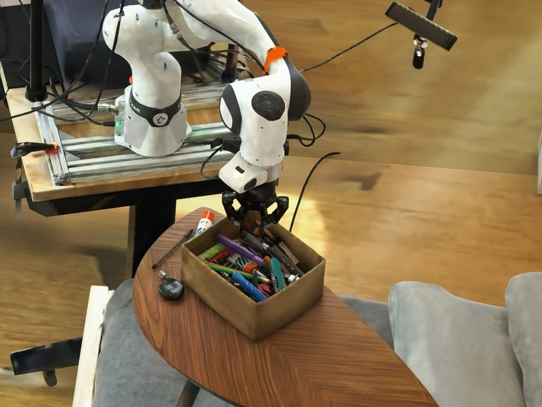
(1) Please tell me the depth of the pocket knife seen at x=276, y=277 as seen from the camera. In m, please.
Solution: 4.36m
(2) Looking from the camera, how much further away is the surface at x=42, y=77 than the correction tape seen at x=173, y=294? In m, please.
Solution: 0.72m
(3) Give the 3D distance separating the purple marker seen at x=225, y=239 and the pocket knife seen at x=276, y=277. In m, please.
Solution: 0.15m
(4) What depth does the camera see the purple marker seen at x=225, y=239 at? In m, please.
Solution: 4.43m
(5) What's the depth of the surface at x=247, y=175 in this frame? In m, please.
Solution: 4.18m
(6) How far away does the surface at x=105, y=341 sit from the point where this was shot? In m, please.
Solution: 5.02m
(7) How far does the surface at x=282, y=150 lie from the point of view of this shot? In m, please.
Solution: 4.19m
